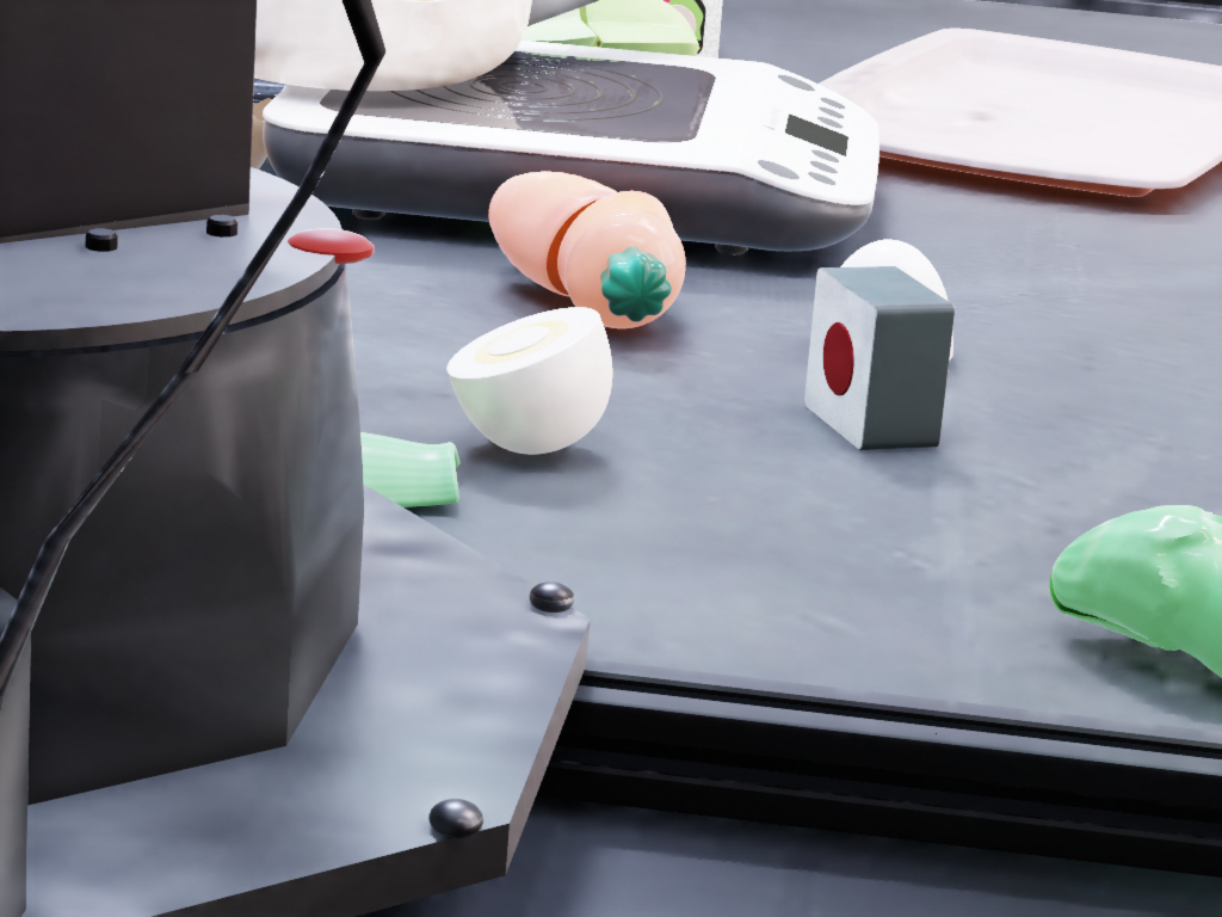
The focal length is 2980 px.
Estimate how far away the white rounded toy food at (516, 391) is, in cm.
70.7
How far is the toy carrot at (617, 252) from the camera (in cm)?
79.6
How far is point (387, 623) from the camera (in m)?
0.527
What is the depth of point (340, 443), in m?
0.491
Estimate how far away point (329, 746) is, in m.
0.478
